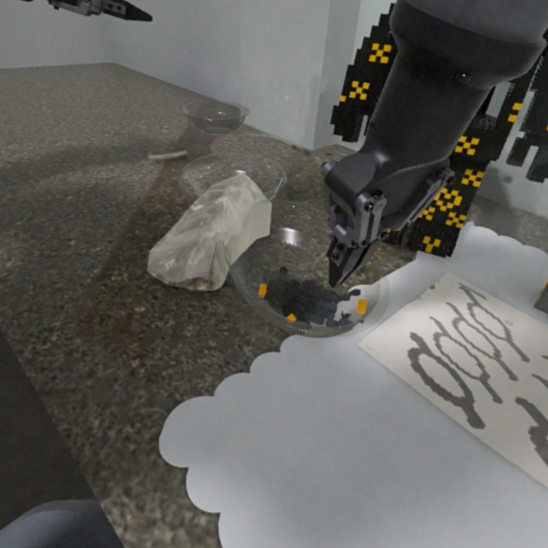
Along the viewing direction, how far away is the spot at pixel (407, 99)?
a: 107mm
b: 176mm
b
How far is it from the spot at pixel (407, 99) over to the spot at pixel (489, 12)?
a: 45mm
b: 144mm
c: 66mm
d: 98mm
a
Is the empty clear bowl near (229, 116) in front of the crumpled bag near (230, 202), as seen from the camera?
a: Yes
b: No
b
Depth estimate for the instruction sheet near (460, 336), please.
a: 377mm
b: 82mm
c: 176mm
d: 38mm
a
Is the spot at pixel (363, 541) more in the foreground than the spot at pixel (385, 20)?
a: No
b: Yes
b
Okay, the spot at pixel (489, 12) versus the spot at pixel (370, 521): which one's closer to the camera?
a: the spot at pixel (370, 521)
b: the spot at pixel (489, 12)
b
